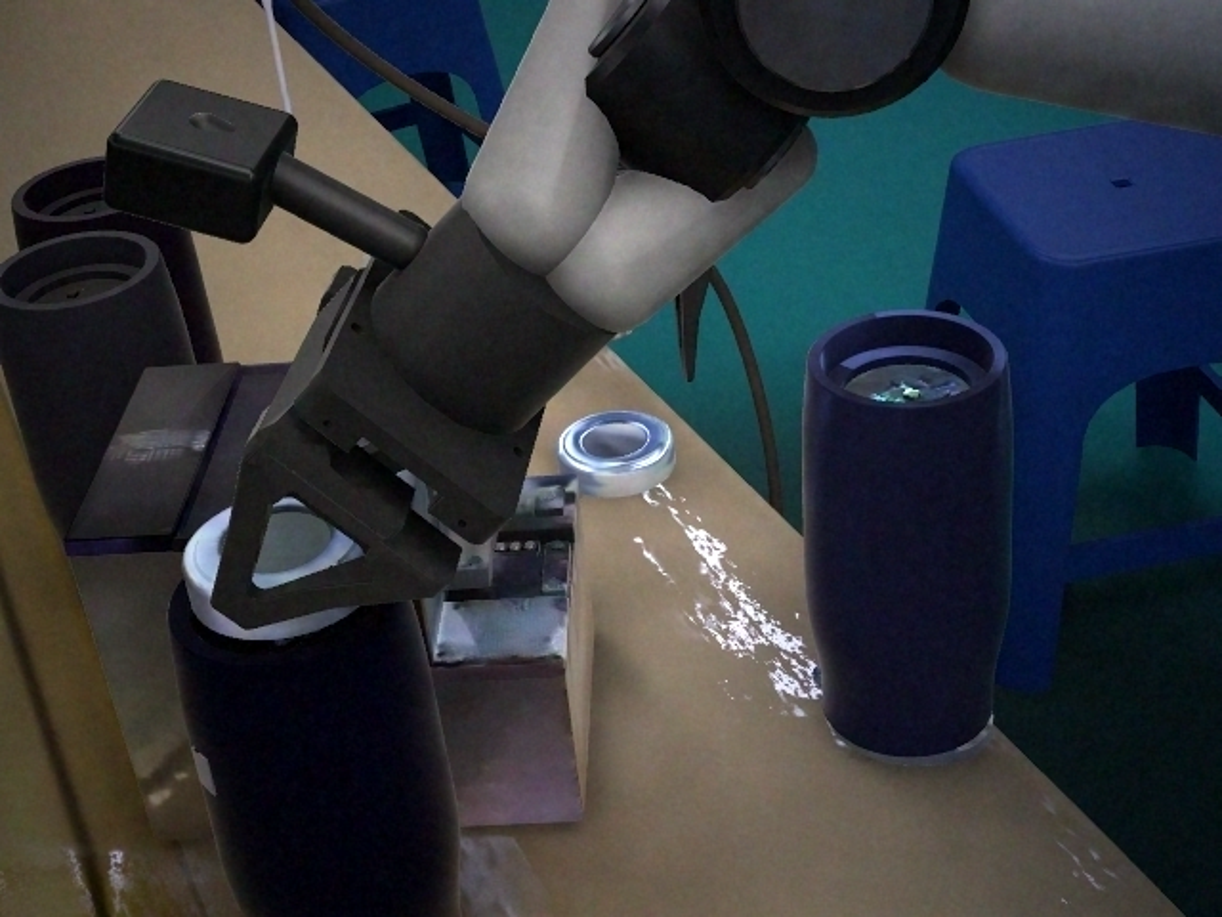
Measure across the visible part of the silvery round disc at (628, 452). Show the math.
Physical size ≈ 5.8 cm
Edges: (557, 459), (673, 448)
Size in pixels = sqrt((673 - 557)^2 + (459 - 448)^2) = 117 px
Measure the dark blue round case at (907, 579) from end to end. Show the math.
Physical size ≈ 18.0 cm
Edges: (907, 309), (907, 766)
Size in pixels = 766 - 309 = 457 px
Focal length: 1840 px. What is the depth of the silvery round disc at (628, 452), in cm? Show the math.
Distance from the camera = focal length * physical size / size in pixels = 1840 * 5.8 / 117 = 91.2 cm
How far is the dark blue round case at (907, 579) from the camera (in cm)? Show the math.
Distance from the camera = focal length * physical size / size in pixels = 1840 * 18.0 / 457 = 72.5 cm
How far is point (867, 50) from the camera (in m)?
0.434
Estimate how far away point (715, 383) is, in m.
2.440
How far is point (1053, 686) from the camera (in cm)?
187.8
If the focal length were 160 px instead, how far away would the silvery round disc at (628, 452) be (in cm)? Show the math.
Distance from the camera = focal length * physical size / size in pixels = 160 * 5.8 / 117 = 7.9 cm
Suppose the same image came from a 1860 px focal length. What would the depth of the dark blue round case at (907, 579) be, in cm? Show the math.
Distance from the camera = focal length * physical size / size in pixels = 1860 * 18.0 / 457 = 73.3 cm
